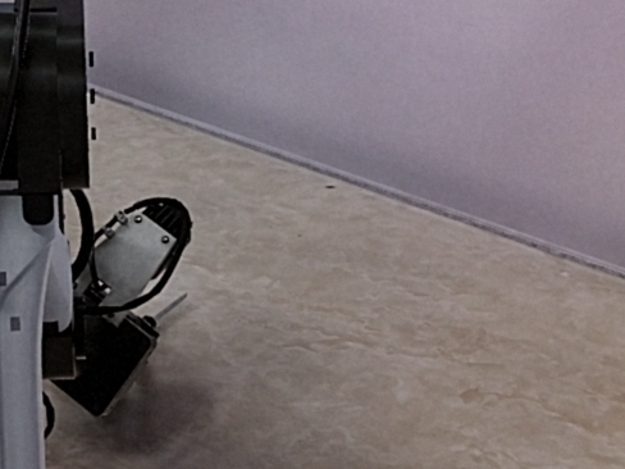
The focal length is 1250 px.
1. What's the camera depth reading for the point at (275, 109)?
Estimated at 131.0 centimetres.
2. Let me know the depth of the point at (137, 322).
I'd estimate 85.3 centimetres.
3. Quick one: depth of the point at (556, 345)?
98.7 centimetres, roughly.
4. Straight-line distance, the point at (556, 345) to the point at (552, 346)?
Just about 0.4 centimetres.
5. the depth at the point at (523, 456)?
It's roughly 86.2 centimetres from the lens.
